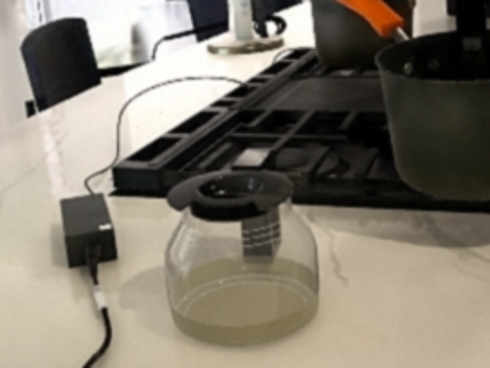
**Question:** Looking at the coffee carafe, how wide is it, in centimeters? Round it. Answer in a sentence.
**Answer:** My estimate is 11 cm.

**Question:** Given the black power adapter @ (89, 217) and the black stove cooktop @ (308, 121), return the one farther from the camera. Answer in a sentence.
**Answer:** The black stove cooktop, it's more distant.

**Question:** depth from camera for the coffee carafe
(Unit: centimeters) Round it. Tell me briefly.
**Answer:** Close to 57 cm.

